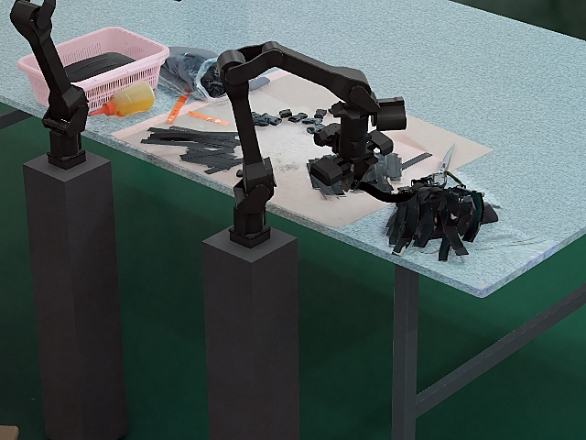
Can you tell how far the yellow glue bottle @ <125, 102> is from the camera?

14.4 ft.

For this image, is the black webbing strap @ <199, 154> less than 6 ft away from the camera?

No.

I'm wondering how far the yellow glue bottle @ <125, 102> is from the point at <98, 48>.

1.0 ft.

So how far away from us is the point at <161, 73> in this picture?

15.1 ft.

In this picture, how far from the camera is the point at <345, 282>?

17.1 ft.

